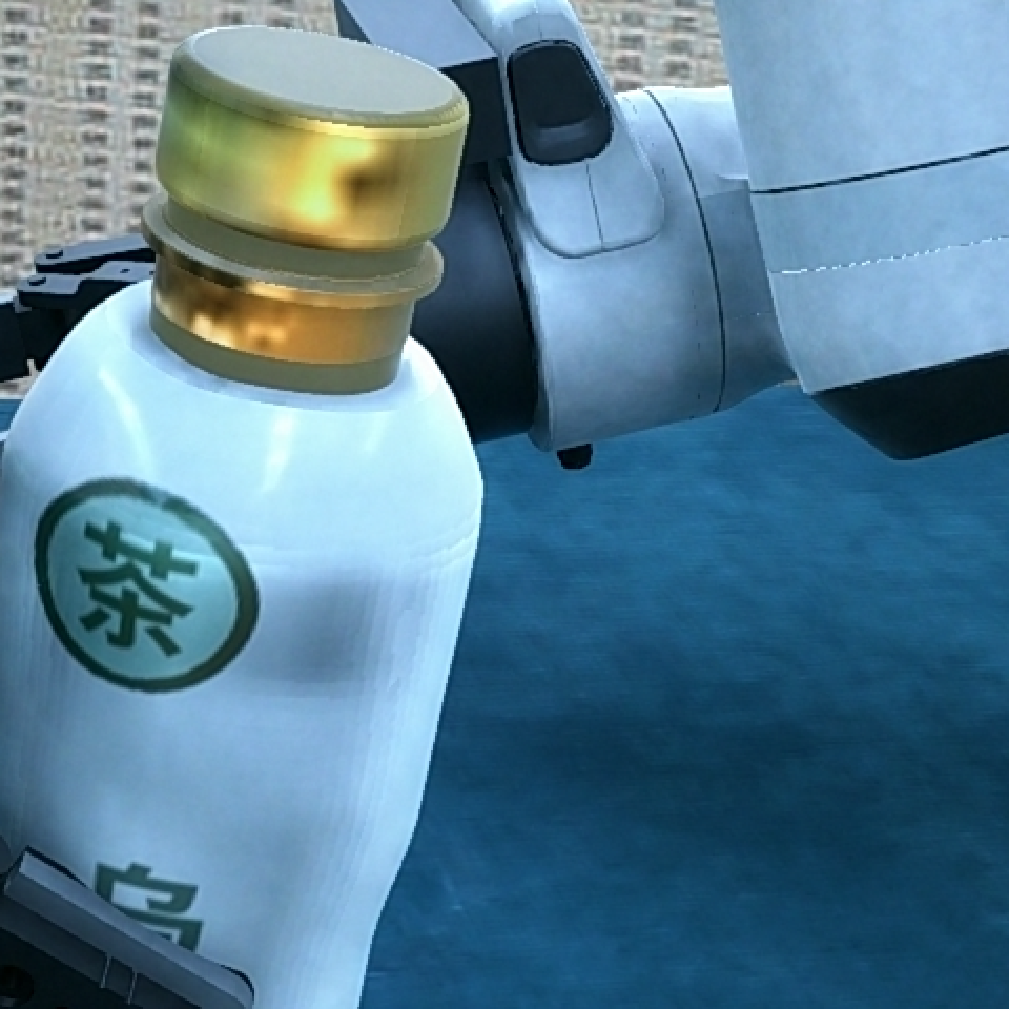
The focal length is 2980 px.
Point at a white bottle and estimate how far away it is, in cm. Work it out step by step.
Location: (152, 753)
Endpoints: (158, 935), (287, 244)
Size in the image = √((287 − 158)² + (935 − 244)²) = 703 px
True size ≈ 9.3 cm
Distance from the camera = focal length × true size ÷ size in the image = 2980 × 9.3 ÷ 703 = 39.4 cm
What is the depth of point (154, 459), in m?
0.366
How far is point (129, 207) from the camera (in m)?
1.443
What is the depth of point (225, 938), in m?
0.391
